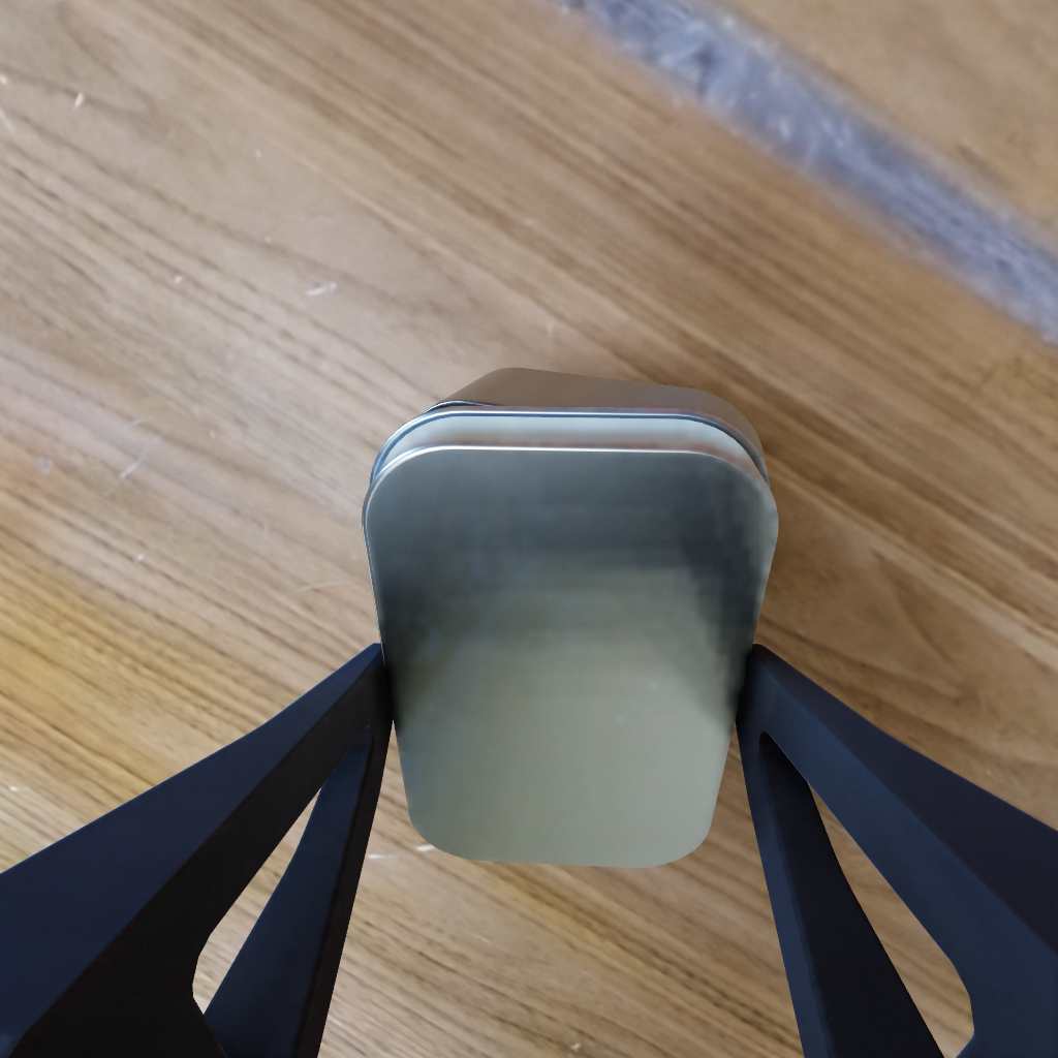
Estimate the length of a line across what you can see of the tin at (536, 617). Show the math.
Actual span ≈ 6.0 cm
Endpoints: (373, 598), (753, 644)
Span in pixels = √((753 - 373)² + (644 - 598)²) = 383 px
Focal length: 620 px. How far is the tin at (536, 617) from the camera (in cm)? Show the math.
Distance = focal length · actual span / span in pixels = 620 · 6.0 / 383 = 9.7 cm
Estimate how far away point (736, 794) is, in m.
0.200
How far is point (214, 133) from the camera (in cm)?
17.3
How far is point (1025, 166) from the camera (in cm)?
16.0
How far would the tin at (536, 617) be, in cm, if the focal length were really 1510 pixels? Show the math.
Distance = focal length · actual span / span in pixels = 1510 · 6.0 / 383 = 23.7 cm
